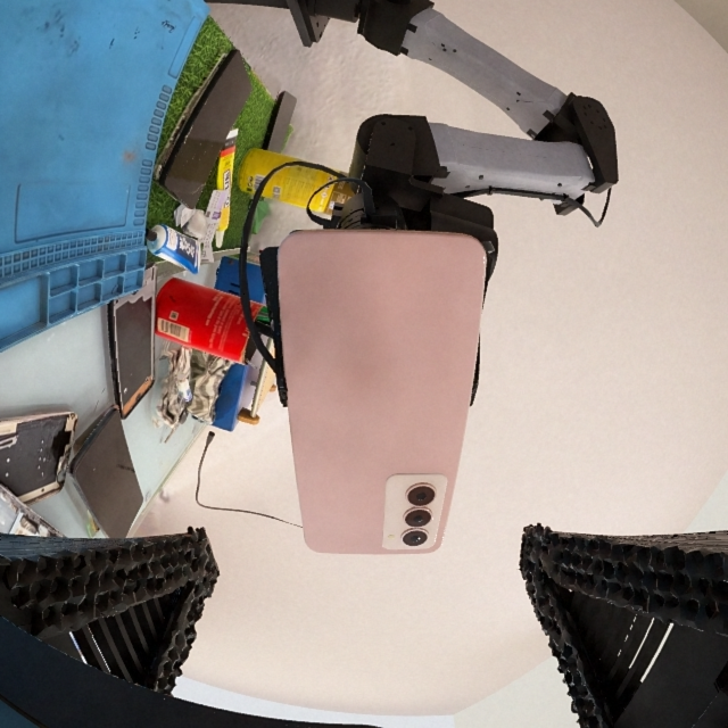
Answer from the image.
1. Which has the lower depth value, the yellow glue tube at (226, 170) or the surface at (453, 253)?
surface at (453, 253)
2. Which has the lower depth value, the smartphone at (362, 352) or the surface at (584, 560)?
surface at (584, 560)
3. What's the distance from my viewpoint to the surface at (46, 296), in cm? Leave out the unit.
16
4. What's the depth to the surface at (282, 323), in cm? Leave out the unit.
13
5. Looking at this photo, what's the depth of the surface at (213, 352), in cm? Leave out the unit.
35
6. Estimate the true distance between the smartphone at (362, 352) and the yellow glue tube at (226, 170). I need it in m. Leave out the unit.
0.35
